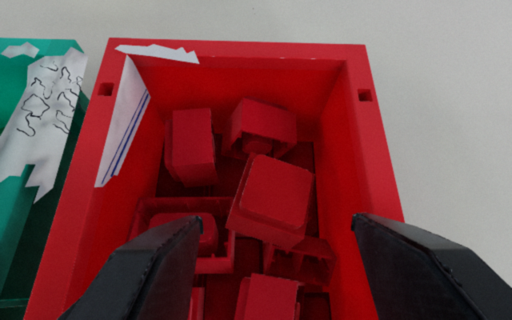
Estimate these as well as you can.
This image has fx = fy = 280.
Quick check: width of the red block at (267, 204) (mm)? 30 mm
